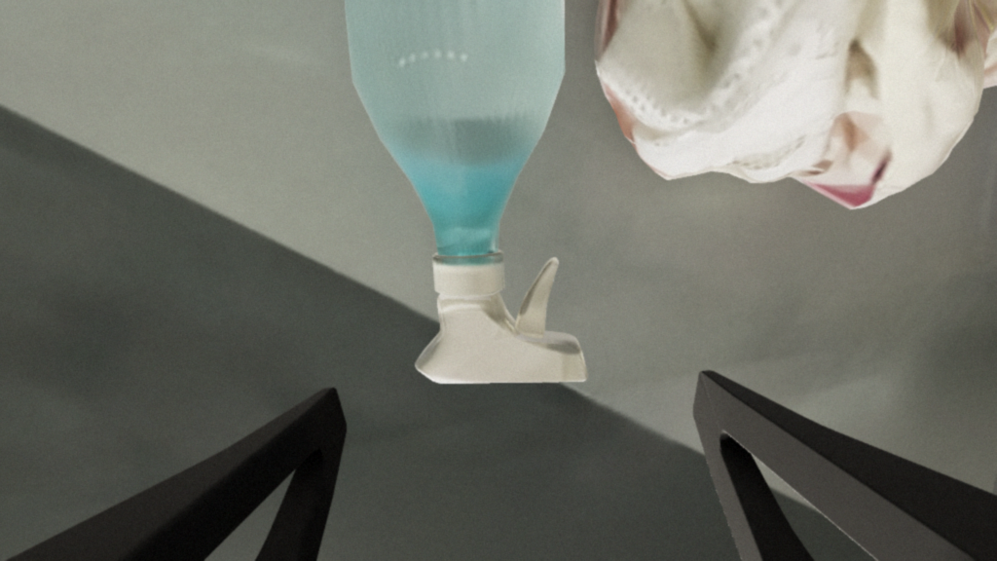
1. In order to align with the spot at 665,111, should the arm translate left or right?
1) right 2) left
1
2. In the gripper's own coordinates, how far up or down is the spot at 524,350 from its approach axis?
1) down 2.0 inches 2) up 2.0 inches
1
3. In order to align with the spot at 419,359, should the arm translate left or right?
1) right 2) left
2
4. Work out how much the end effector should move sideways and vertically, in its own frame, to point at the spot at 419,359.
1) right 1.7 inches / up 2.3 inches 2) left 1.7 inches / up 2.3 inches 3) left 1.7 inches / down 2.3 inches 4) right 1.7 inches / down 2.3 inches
3
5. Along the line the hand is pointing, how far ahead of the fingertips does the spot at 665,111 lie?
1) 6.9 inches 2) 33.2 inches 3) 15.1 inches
1
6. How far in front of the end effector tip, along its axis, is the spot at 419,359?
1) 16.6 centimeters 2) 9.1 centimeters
2
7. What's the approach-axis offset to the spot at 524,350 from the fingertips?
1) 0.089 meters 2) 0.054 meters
1
